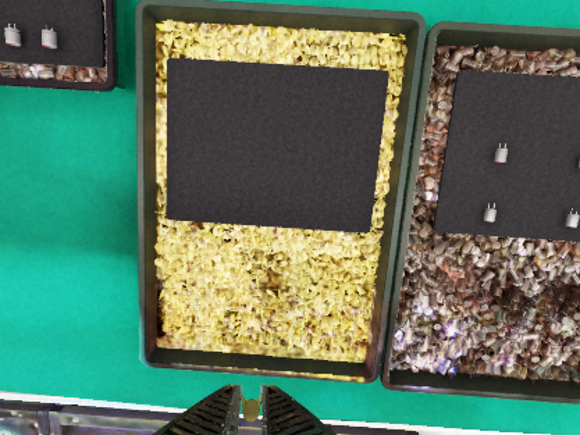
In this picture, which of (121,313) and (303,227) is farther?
(121,313)

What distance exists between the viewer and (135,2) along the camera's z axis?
263 mm

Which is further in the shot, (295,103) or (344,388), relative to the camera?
(344,388)

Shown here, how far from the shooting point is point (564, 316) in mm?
278

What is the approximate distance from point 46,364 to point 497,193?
1.238ft

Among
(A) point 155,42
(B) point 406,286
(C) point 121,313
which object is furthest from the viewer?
(C) point 121,313

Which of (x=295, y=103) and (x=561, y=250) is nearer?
(x=295, y=103)

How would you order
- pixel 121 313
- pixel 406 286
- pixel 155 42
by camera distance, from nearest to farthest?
1. pixel 155 42
2. pixel 406 286
3. pixel 121 313

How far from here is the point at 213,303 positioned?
0.891ft

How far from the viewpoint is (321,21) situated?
9.47 inches

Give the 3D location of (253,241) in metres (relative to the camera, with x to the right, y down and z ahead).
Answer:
(-0.027, 0.018, 0.266)

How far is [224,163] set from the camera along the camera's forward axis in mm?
257

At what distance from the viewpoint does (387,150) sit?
0.26 meters

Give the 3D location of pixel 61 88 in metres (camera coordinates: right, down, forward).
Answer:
(-0.147, -0.083, 0.236)

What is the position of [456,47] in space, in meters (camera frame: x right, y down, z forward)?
(0.109, -0.111, 0.256)

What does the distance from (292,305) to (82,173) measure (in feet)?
0.62

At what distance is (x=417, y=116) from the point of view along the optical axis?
9.57 inches

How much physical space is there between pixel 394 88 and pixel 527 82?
85mm

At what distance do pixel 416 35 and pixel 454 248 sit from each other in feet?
0.47

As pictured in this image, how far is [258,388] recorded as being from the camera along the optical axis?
0.977 feet

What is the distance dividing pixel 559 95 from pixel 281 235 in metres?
0.20

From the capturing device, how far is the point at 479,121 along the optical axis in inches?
10.11

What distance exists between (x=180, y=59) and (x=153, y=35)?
0.02m
